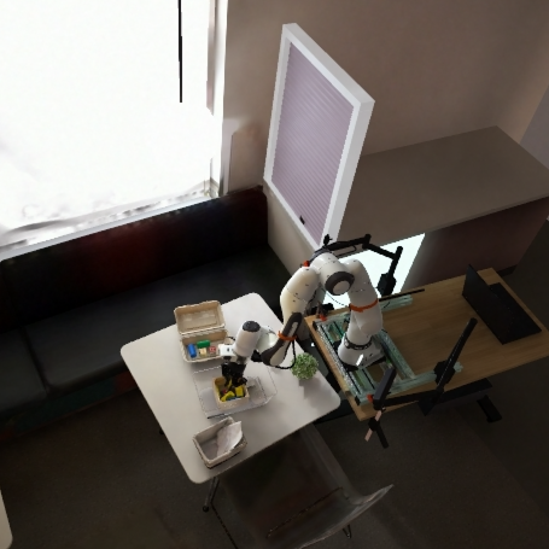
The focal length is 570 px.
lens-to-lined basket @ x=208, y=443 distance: 236 cm
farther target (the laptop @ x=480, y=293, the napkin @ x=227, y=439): The laptop
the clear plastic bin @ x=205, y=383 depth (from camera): 253 cm
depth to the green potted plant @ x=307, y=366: 255 cm
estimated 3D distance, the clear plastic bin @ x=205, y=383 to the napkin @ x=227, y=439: 30 cm
